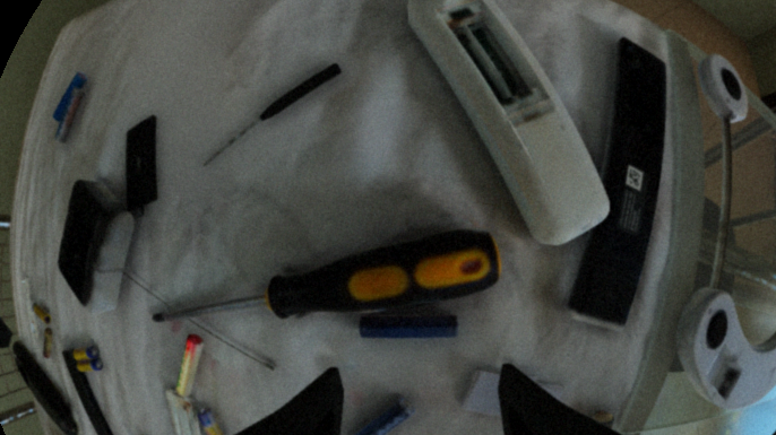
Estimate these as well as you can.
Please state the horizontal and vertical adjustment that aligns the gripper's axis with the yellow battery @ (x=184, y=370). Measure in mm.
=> 133 left / 31 down
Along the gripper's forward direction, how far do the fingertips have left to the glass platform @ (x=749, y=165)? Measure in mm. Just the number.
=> 67
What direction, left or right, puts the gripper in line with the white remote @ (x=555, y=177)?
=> right
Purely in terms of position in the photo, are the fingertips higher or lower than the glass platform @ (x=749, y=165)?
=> lower
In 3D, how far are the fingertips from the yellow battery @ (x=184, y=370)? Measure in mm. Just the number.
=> 138
